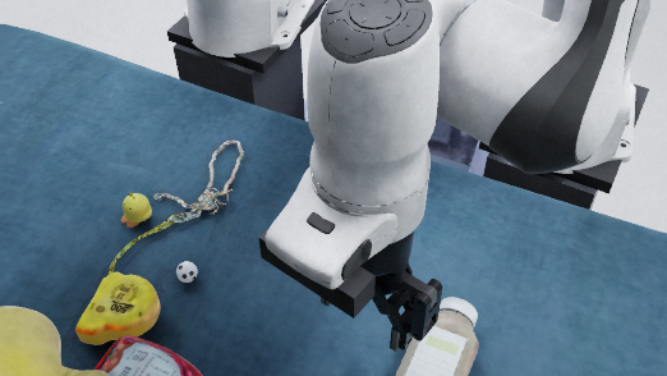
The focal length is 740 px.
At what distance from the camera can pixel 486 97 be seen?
48.5 centimetres

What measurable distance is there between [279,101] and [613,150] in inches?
20.46

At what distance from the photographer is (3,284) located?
82.0 centimetres

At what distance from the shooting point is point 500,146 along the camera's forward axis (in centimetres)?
49.8

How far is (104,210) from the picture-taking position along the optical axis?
892 millimetres

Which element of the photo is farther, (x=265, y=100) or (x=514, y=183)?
(x=265, y=100)

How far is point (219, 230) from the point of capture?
86.9 centimetres

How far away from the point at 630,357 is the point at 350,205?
1.335ft

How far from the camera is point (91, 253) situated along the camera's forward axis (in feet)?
2.782

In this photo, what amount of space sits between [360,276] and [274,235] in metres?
0.069

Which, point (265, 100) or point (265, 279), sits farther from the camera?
point (265, 100)

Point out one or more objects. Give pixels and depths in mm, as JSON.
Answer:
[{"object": "small yellow toy", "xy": [132, 205], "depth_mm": 857}, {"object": "yellow tape measure", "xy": [124, 296], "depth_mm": 764}, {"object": "knotted rope", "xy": [206, 205], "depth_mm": 883}]

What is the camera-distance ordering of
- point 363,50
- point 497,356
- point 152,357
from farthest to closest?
point 497,356
point 152,357
point 363,50

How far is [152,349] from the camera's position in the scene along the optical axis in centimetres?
70.8

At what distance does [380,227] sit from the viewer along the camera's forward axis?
0.518m

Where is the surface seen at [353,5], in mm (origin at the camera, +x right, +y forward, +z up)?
(12, 452, 111)

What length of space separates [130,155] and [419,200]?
534 millimetres

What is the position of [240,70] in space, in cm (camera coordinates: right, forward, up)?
(-13.5, 107.5, 17.0)
